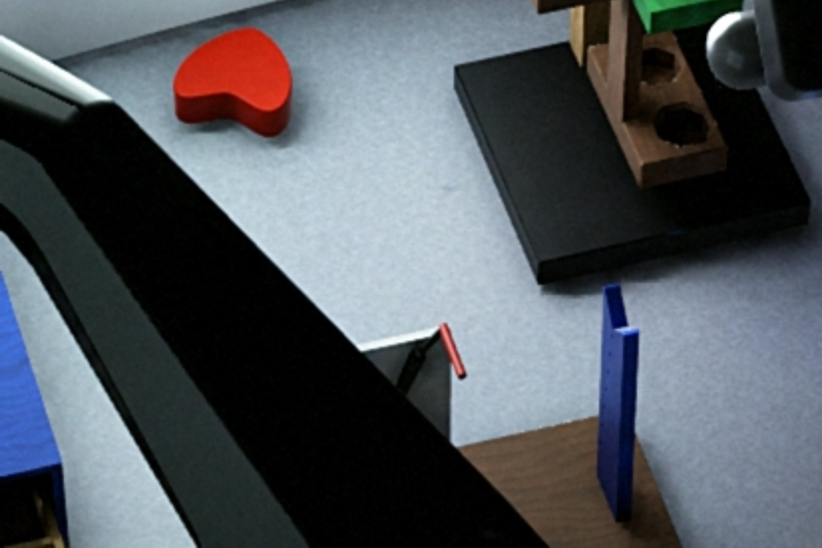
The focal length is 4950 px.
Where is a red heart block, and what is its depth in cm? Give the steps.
Position in the image: (219, 90)
Endpoints: (173, 82), (292, 82)
Size in pixels = 292 - 173 = 119 px
True size: about 5.5 cm
Depth = focal length * true size / size in pixels = 4950 * 5.5 / 119 = 228.8 cm
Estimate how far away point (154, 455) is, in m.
1.54
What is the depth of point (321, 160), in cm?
227.4
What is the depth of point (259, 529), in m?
1.52
